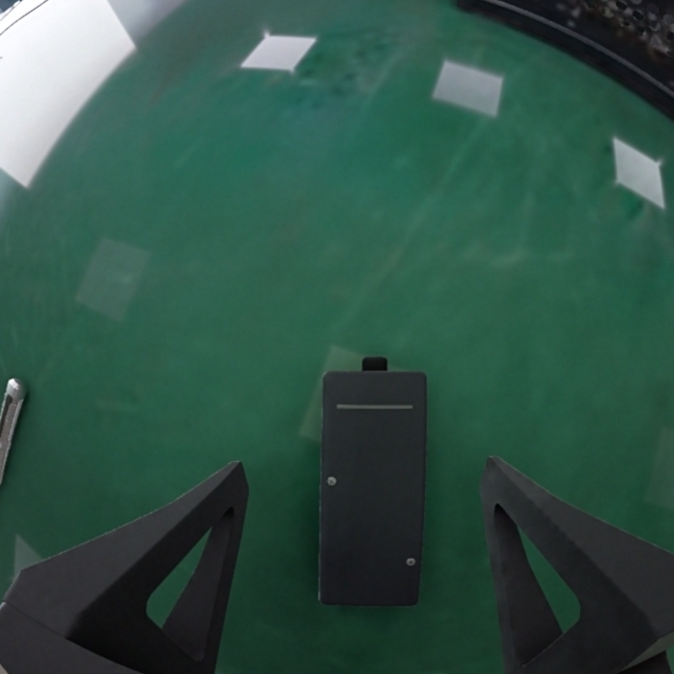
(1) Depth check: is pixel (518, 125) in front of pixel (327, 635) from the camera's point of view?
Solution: no
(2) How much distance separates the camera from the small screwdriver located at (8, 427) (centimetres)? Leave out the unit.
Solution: 17.9
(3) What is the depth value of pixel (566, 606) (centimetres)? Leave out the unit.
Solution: 14.0
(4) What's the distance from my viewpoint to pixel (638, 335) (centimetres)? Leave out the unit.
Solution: 16.9
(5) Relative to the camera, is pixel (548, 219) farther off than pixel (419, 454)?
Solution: yes
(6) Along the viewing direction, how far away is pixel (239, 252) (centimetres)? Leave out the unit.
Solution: 19.9
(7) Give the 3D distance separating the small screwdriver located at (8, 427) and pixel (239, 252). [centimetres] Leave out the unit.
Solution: 21.3
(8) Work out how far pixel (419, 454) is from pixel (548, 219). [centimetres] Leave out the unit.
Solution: 16.2
